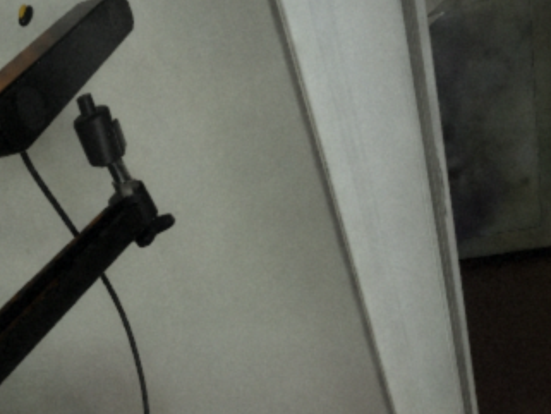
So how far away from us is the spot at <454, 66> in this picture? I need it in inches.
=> Close to 53.4 inches.
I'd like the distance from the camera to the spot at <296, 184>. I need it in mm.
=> It's roughly 546 millimetres from the lens.
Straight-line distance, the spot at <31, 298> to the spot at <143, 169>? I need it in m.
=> Just about 0.281 metres.
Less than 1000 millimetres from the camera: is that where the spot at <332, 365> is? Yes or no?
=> Yes.
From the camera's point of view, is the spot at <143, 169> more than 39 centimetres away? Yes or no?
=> Yes.
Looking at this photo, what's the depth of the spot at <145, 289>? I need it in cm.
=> It's roughly 63.0 centimetres from the lens.
